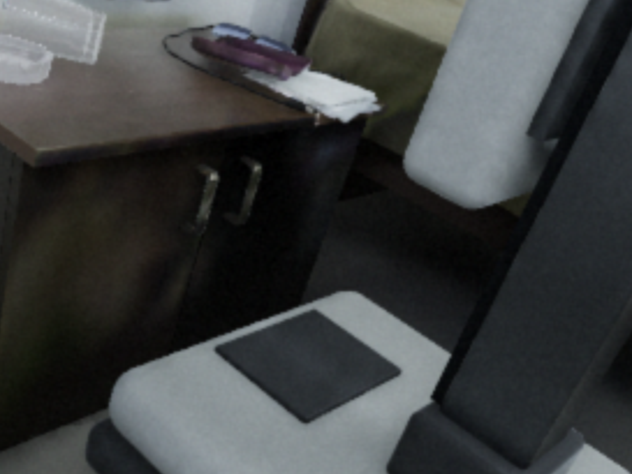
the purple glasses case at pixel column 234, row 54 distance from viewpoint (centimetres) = 109
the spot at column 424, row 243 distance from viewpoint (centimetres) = 195
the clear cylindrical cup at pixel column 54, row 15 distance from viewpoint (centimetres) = 94
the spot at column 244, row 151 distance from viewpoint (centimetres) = 103
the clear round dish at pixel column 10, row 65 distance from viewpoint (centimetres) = 85
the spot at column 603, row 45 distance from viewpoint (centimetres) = 74
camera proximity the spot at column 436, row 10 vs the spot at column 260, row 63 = spot at column 260, row 63
